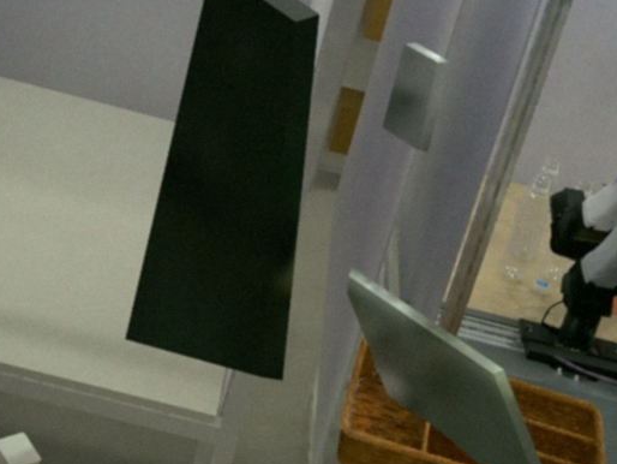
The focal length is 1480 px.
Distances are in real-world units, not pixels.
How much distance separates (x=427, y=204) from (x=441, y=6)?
2.442 feet

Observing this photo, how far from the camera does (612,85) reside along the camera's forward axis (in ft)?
10.69

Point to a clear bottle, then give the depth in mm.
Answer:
(527, 237), 2812 mm

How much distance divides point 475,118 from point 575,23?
2.882 feet

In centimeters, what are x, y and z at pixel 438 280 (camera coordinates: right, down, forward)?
(21.0, 7.9, 238.3)

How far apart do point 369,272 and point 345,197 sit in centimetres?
74.8

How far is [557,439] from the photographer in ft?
7.36

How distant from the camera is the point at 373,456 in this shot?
208.9 cm

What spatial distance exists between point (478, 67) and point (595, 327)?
19.69 inches

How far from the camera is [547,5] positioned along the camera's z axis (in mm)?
2123

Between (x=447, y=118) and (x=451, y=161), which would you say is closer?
(x=451, y=161)

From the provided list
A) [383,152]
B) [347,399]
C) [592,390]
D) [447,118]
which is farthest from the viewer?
[447,118]

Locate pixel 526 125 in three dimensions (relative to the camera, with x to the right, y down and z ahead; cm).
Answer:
(32.2, -15.7, 218.0)

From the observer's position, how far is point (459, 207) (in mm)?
2365

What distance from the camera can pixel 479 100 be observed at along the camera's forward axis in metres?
2.44

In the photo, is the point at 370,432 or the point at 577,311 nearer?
the point at 370,432

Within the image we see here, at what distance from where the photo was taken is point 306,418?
3.64 metres

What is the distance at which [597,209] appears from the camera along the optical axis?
256.5 centimetres
